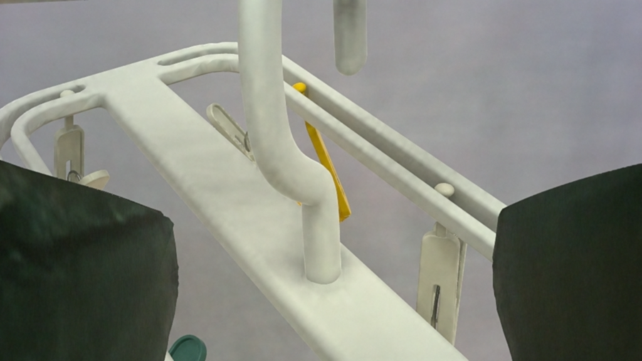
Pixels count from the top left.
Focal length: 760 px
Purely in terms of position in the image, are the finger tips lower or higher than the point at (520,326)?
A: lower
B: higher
B
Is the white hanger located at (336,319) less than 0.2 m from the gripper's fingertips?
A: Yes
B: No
A
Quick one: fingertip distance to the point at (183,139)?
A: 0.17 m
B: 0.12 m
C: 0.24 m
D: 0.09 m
A
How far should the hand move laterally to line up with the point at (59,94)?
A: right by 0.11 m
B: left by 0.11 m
B
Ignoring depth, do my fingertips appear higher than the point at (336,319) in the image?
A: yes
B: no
A
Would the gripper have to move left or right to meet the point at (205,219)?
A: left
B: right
A
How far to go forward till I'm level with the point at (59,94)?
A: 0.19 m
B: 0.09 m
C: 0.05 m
A
